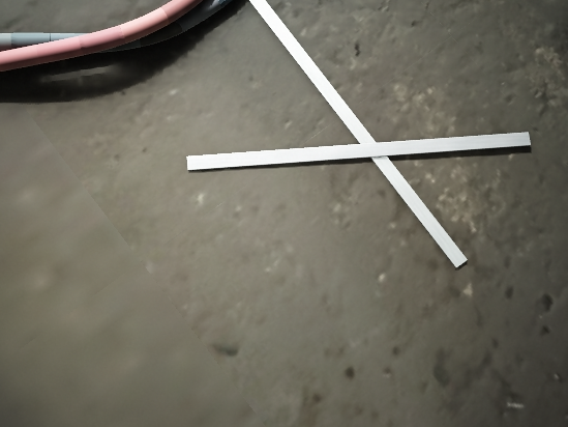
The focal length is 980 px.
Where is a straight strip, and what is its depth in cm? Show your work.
Pixel: (299, 158)
Opposite edges: (187, 163), (529, 138)
Size in pixels = sqrt((529 - 187)^2 + (163 - 138)^2) = 343 px
True size ≈ 34.4 cm
Depth = focal length * true size / size in pixels = 980 * 34.4 / 343 = 98.3 cm
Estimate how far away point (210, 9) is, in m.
1.001
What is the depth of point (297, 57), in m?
1.005
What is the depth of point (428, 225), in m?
0.957
